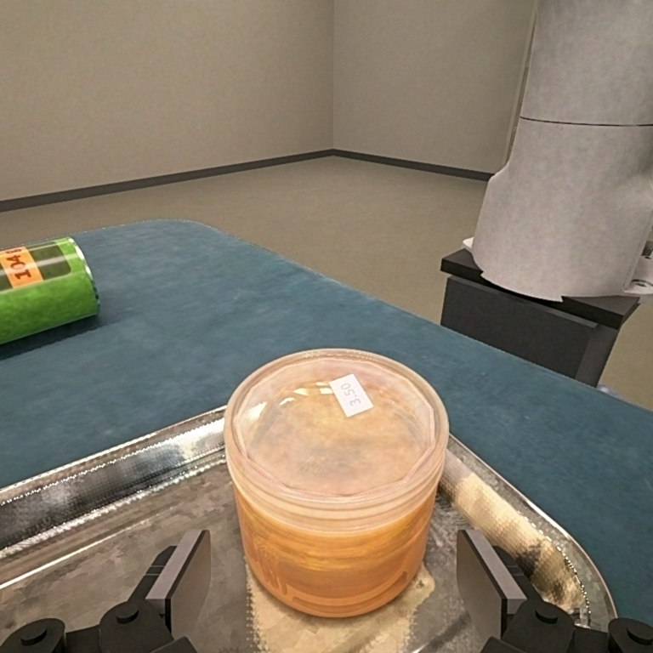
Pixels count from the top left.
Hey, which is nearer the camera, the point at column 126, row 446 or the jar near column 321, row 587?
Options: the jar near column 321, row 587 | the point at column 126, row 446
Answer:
the jar near column 321, row 587
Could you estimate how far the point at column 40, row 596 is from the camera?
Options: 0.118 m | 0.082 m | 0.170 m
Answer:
0.170 m
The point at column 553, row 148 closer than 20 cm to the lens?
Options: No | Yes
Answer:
No
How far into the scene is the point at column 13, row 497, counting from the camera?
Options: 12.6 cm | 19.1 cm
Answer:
19.1 cm
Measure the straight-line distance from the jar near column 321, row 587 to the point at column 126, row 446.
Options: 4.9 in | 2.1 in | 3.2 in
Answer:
4.9 in
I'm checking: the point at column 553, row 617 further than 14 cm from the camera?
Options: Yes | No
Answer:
No
